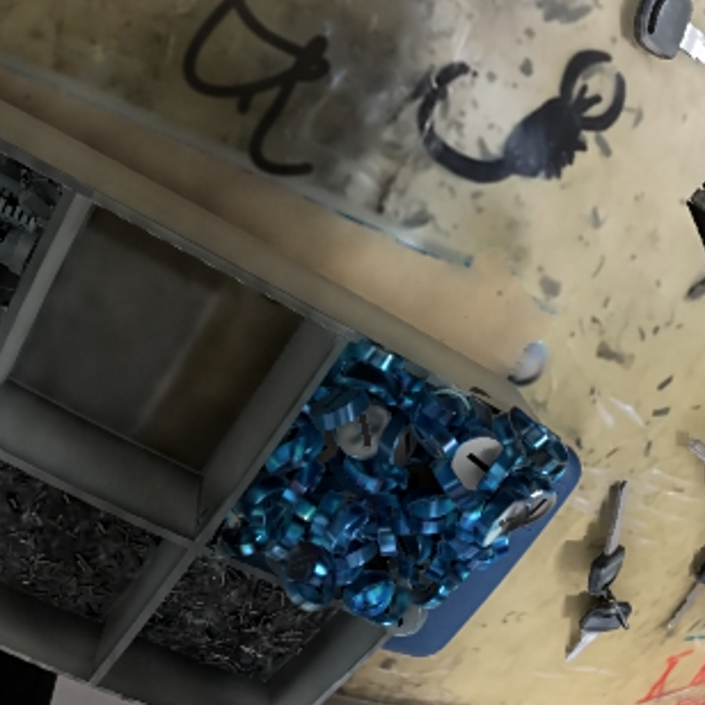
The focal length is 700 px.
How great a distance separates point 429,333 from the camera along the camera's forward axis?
243mm

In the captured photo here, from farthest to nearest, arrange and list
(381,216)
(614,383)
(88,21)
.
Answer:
(614,383) → (381,216) → (88,21)

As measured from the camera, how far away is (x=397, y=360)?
19.2 cm

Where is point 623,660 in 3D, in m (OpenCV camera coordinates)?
(0.154, 0.170, 0.348)

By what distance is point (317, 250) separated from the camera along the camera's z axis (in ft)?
0.734

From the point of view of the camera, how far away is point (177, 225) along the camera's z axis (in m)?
0.177

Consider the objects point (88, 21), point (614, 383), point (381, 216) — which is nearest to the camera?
point (88, 21)

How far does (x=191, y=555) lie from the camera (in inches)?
8.47

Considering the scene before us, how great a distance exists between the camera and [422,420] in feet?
0.653

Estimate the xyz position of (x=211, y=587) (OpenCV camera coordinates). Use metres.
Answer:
(-0.052, 0.093, 0.262)

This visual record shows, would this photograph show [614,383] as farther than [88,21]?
Yes

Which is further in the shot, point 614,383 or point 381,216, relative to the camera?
point 614,383

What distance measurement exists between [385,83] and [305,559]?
0.150 m

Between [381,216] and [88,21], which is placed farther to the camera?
[381,216]

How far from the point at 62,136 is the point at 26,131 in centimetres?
1.9

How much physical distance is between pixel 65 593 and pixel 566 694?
271 mm

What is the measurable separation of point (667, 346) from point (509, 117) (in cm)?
11.5

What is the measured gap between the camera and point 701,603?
1.116 feet

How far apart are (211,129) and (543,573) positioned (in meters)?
0.235

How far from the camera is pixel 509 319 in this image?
0.806ft

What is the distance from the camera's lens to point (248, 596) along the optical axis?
266 millimetres

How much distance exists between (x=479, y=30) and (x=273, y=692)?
0.273 metres

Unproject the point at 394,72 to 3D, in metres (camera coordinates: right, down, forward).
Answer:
(0.015, -0.085, 0.204)
